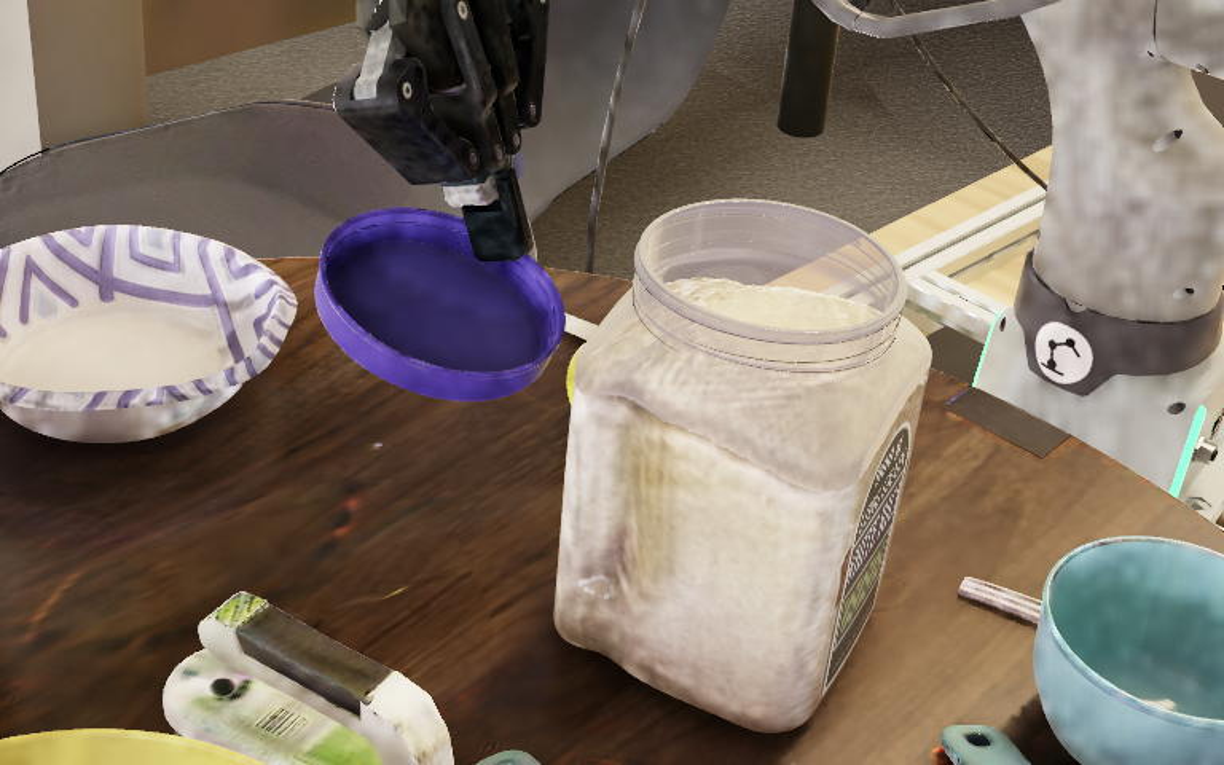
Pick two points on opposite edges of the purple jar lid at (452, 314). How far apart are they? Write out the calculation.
Real span: about 9.5 cm
Edge pixels: (324, 243), (546, 367)
Span in pixels = sqrt((546 - 324)^2 + (367 - 243)^2) = 254 px
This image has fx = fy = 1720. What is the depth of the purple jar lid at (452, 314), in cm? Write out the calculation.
Depth = focal length * real span / span in pixels = 1720 * 9.5 / 254 = 64.3 cm
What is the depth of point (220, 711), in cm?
53.8
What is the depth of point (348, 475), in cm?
69.1
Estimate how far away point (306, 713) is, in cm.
54.0
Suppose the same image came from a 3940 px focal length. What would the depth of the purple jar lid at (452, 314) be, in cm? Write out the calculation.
Depth = focal length * real span / span in pixels = 3940 * 9.5 / 254 = 147.4 cm
